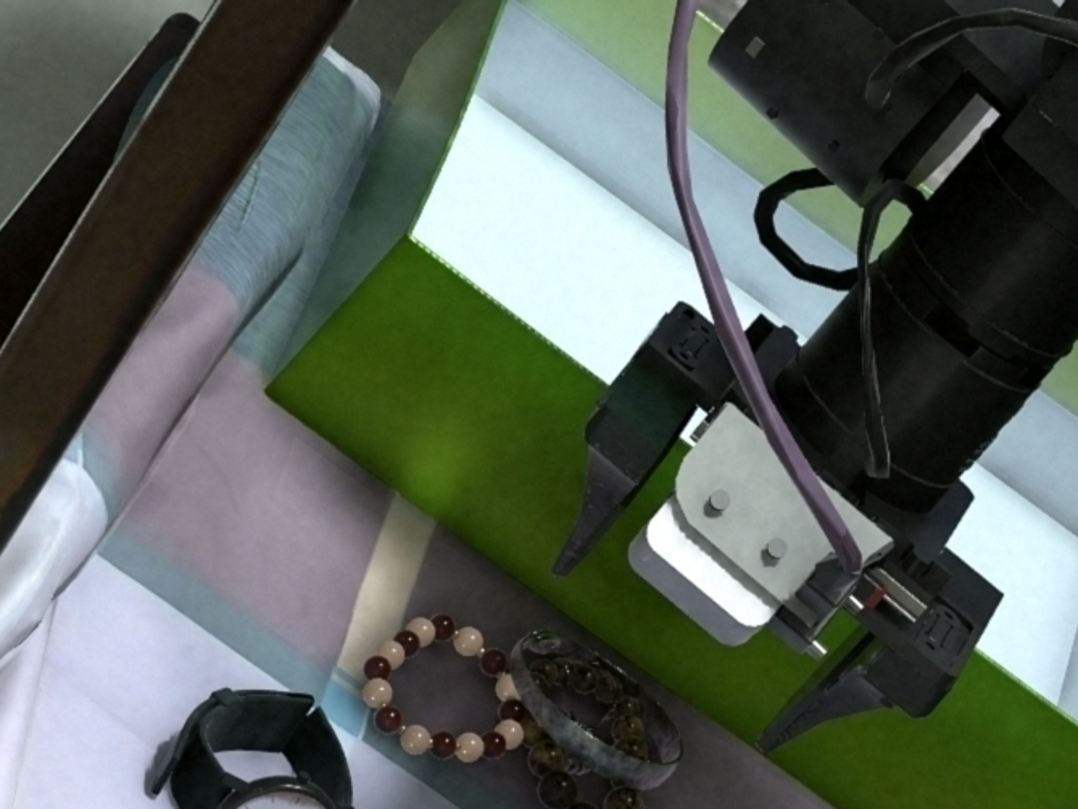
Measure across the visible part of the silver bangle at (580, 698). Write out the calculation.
Actual size ≈ 5.8 cm
Edge pixels: (517, 644), (669, 775)
Size in pixels = √((669 - 517)² + (775 - 644)²) = 201 px
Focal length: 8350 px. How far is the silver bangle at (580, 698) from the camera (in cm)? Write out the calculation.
Distance = focal length × actual size / size in pixels = 8350 × 5.8 / 201 = 240.9 cm
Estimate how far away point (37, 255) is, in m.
2.430
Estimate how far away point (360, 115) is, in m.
2.553
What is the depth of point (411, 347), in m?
2.424
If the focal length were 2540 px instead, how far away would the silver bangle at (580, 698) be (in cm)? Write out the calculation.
Distance = focal length × actual size / size in pixels = 2540 × 5.8 / 201 = 73.3 cm
